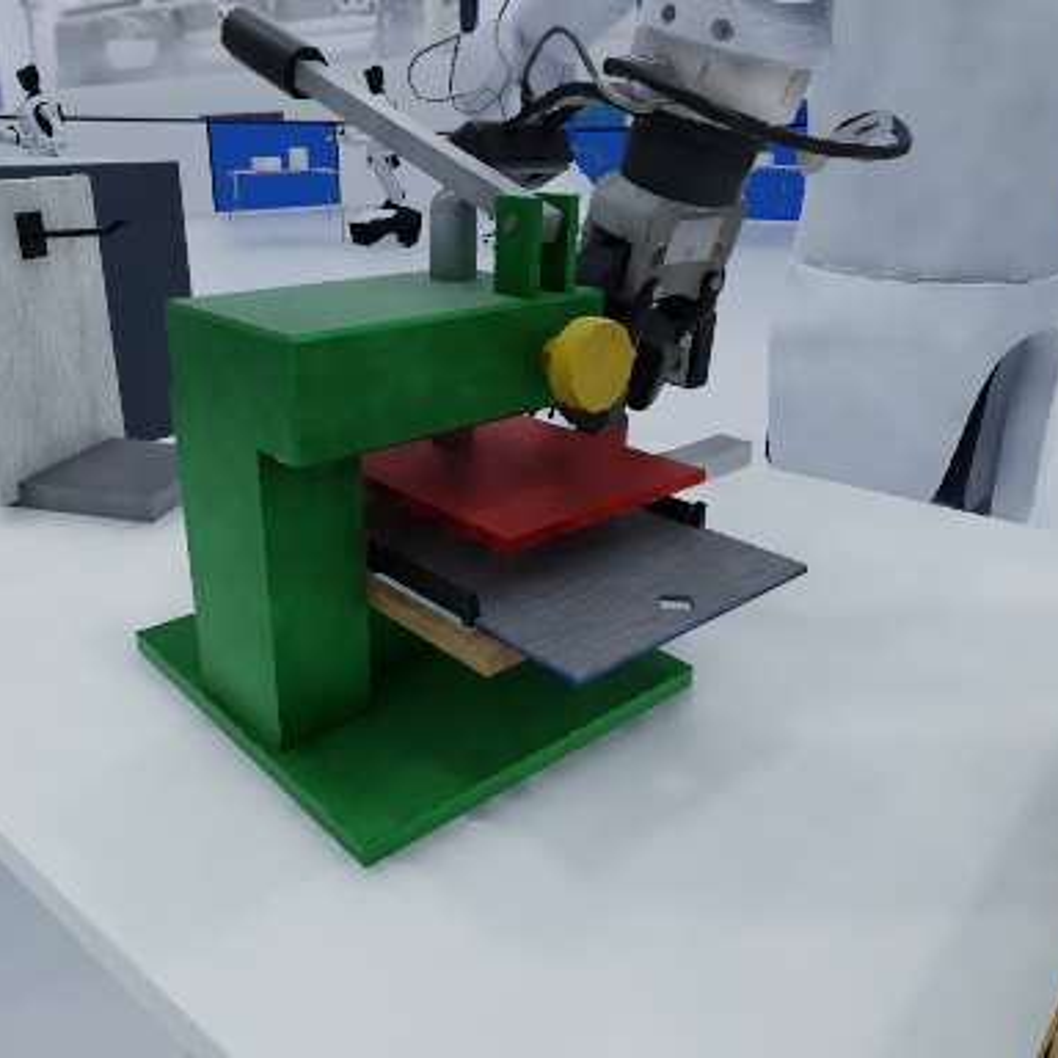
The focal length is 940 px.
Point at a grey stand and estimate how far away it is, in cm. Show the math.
Position in the image: (56, 389)
Endpoints: (21, 179), (89, 514)
Span in the image = √((89 - 21)² + (514 - 179)²) = 342 px
Real span ≈ 22.9 cm
Depth = focal length · real span / span in the image = 940 · 22.9 / 342 = 62.9 cm
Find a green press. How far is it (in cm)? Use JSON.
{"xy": [378, 411], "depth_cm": 32.6}
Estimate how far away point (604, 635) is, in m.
0.331
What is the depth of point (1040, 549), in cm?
59.2
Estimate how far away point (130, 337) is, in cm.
145.5
